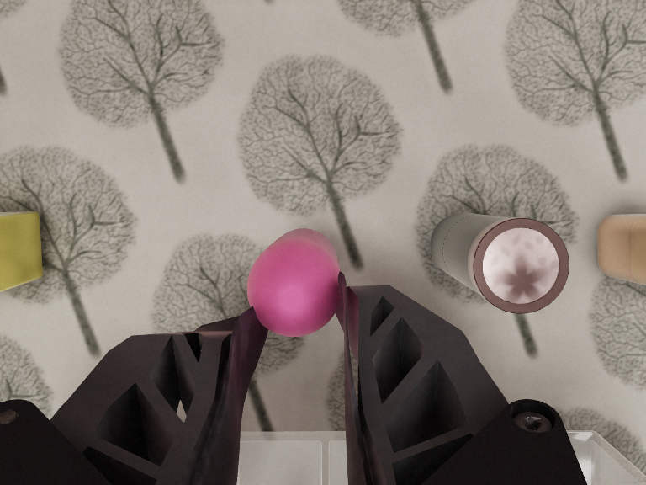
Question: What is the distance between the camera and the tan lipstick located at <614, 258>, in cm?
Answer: 22.6 cm.

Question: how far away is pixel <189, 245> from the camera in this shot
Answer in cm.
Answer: 24.3 cm.

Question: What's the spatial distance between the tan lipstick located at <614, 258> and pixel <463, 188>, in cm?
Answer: 4.9 cm.

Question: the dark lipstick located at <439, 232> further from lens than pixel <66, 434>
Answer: Yes.

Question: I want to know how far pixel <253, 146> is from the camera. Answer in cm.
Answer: 24.1 cm.

